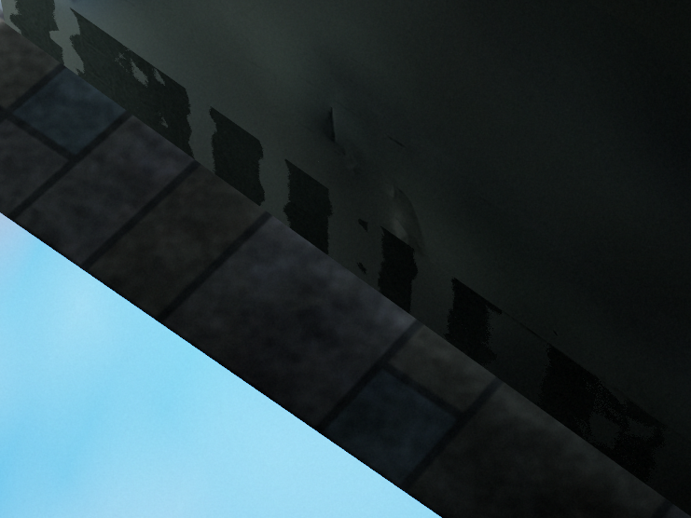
(1) Say the depth of point (537, 243). (Unit: m) Format: JSON
Solution: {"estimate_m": 2.01}
(2) Has point (354, 316) got more than 4 metres of space between it and the camera? Format: JSON
Solution: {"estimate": false}
(3) what depth is point (447, 337) at
(Unit: m) Format: JSON
Solution: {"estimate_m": 2.27}
(4) From this vantage point, how far off is point (26, 177)? (Unit: m) Format: JSON
Solution: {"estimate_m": 2.41}
(5) Quick one: depth of point (6, 215)? (Unit: m) Format: JSON
Solution: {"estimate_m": 2.38}
(6) how far apart point (235, 231) and point (6, 215)
(Unit: m) Format: JSON
Solution: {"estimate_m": 0.28}
(7) How far does point (443, 362) sit from point (354, 316)? (Unit: m) Format: JSON
Solution: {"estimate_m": 0.12}
(8) What's the z-distance of point (443, 362) from the camera? (Unit: m) Format: JSON
Solution: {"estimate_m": 2.26}
